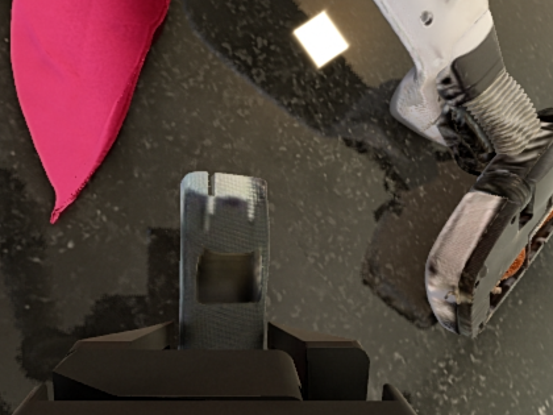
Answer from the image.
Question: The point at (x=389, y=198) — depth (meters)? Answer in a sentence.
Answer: Along the camera's viewing axis, the point at (x=389, y=198) is 0.362 meters out.

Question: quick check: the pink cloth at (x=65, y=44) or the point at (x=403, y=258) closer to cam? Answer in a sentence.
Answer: Of the pink cloth at (x=65, y=44) and the point at (x=403, y=258), the lower depth value goes to the pink cloth at (x=65, y=44).

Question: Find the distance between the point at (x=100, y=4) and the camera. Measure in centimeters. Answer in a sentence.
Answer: The camera sees the point at (x=100, y=4) at a depth of 26.5 centimeters.

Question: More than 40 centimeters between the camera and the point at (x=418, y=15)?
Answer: No

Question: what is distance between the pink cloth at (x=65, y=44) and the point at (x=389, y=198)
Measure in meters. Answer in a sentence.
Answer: Going straight from the pink cloth at (x=65, y=44) to the point at (x=389, y=198) covers 0.302 meters.

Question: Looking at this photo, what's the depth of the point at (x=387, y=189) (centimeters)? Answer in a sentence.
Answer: The point at (x=387, y=189) sits 36.3 centimeters from the camera.

